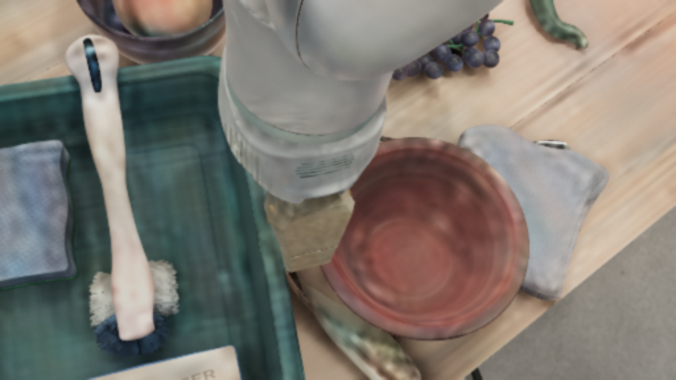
Q1. For the log: distance between the white brush seen at <137, 326> and the green curved vegetable seen at <543, 17>?
A1. Estimated: 47.4 cm.

Q2. Estimate depth: the white brush seen at <137, 326>.
A2. It's roughly 54.9 cm from the lens.

Q3. Of the surface at <134, 248> and the green curved vegetable seen at <543, 17>, which is a longer way from the camera?
A3. The green curved vegetable seen at <543, 17> lies farther out.

Q4. Estimate, in the real 3D scene, the distance from the dark purple grapes seen at <452, 63> to the surface at <134, 248>.
A4. Somewhere around 33.2 cm.

Q5. Tell which is farther away: the surface at <437, 151> or the dark purple grapes seen at <452, 63>.
A5. That's the dark purple grapes seen at <452, 63>.

